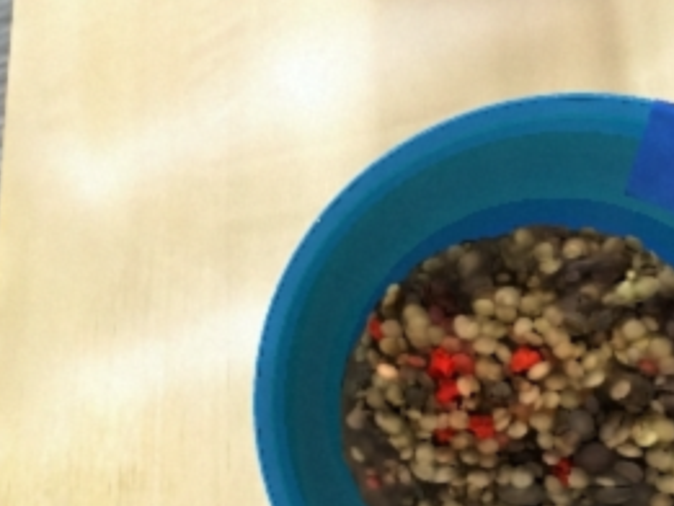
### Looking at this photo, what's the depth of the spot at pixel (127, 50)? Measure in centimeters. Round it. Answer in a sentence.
Measured from the camera, the spot at pixel (127, 50) is 26cm away.

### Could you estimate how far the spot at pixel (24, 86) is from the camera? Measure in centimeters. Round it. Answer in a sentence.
The camera sees the spot at pixel (24, 86) at a depth of 28cm.

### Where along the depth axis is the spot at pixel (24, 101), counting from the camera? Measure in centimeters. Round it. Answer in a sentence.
In camera coordinates, the spot at pixel (24, 101) has a depth of 28cm.

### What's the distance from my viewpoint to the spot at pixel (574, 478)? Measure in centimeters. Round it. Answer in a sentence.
The spot at pixel (574, 478) is at a depth of 12cm.

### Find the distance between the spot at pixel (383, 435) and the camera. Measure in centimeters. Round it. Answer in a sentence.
From the viewpoint of this photo, the spot at pixel (383, 435) is 13cm away.

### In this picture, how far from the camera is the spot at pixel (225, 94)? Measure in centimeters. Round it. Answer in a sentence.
The spot at pixel (225, 94) sits 23cm from the camera.

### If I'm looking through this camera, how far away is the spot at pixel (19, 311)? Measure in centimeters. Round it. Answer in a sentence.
The z-distance from the camera to the spot at pixel (19, 311) is 24cm.

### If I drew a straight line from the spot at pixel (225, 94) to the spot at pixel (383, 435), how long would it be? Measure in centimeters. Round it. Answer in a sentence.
The distance separating the spot at pixel (225, 94) and the spot at pixel (383, 435) is roughly 15cm.

